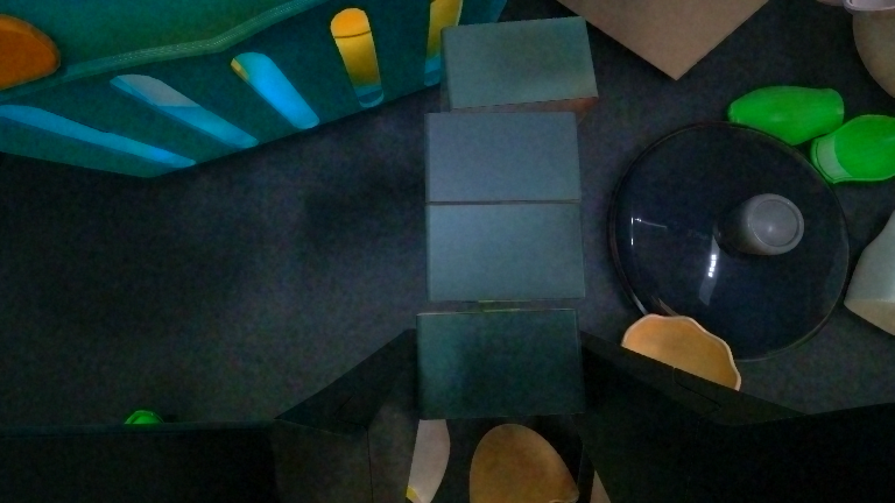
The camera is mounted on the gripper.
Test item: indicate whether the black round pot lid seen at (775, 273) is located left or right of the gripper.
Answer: Hmm, right.
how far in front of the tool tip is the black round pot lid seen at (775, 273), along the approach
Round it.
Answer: That'd be 0.06 meters.
